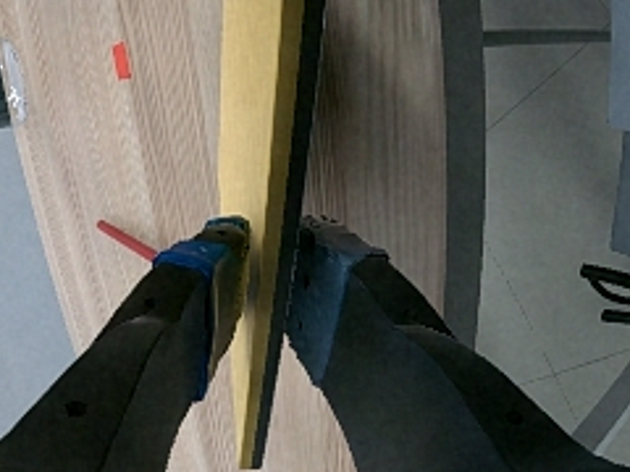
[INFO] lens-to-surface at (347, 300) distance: 9.1 cm
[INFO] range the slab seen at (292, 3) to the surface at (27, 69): 49.4 cm
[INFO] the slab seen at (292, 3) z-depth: 6.6 cm
